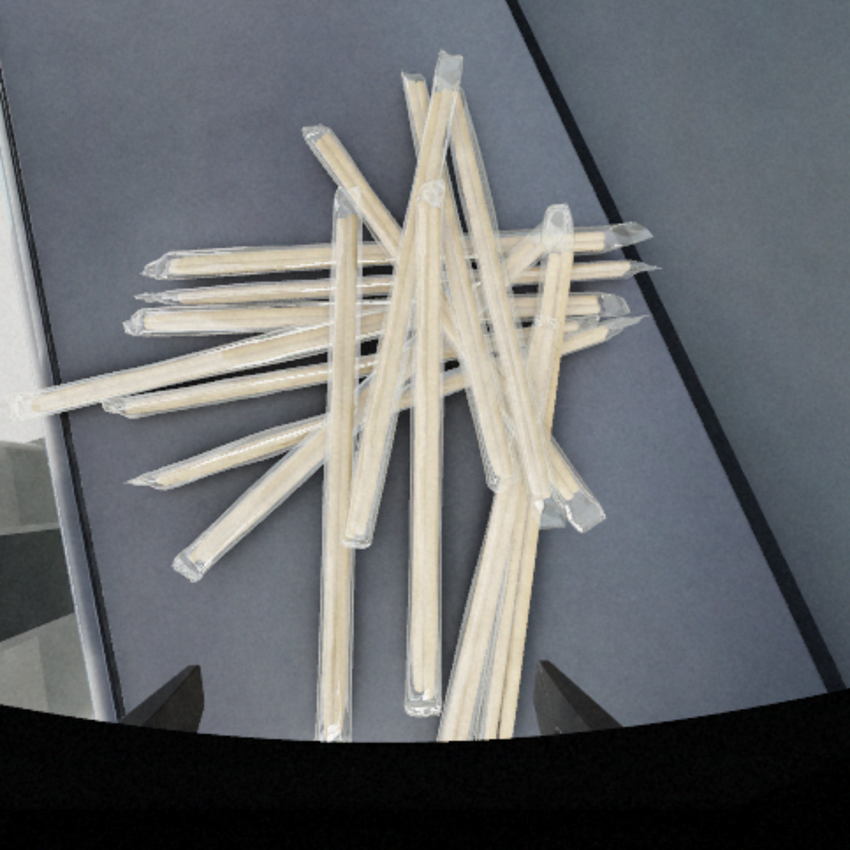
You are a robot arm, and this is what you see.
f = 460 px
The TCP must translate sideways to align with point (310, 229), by 35 mm to the left.
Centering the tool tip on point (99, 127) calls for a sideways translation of 156 mm to the left.
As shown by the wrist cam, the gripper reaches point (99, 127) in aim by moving up.
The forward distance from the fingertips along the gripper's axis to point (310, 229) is 164 mm.
